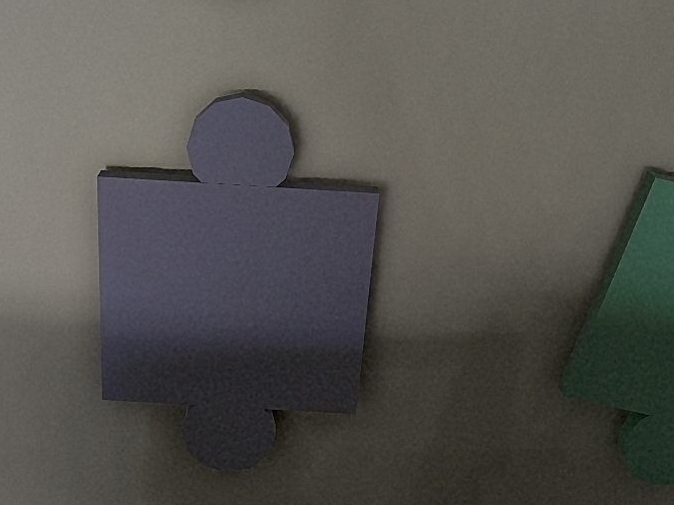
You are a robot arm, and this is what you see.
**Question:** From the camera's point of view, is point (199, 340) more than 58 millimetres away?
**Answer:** Yes

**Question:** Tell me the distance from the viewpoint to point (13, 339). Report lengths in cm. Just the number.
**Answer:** 8.8

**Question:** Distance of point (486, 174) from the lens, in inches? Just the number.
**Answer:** 3.3

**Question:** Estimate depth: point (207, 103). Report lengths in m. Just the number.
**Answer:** 0.081

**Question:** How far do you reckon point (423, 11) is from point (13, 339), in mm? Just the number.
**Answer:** 48

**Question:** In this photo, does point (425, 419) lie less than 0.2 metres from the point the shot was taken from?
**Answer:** Yes

